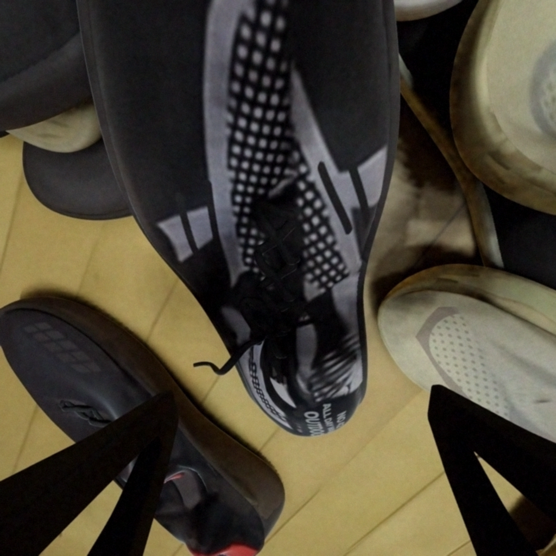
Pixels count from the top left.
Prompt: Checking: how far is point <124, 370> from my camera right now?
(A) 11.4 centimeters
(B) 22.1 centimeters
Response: B

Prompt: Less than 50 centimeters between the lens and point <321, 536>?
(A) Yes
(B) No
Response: A

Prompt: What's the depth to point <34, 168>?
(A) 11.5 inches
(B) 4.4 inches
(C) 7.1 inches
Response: C

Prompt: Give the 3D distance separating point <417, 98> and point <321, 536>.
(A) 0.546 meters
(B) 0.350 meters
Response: B

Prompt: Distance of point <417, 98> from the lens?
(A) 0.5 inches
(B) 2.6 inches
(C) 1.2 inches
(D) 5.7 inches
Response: D

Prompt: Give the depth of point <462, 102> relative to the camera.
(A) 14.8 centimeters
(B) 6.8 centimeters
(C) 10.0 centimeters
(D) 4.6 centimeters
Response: C

